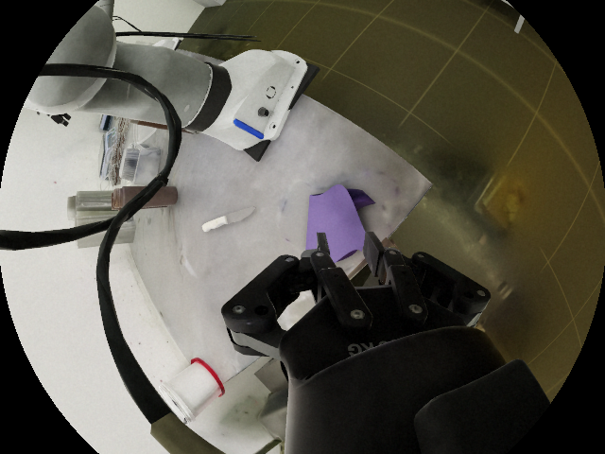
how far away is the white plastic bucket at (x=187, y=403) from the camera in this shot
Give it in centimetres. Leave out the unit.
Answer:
43.1
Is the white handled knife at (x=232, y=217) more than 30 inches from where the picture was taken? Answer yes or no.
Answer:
no
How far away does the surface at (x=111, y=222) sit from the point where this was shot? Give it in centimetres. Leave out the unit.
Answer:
6.7
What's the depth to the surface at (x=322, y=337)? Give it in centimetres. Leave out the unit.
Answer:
7.0
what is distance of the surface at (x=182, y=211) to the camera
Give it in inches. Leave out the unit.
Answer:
20.4
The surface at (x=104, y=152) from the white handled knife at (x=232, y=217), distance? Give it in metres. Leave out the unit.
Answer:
1.389
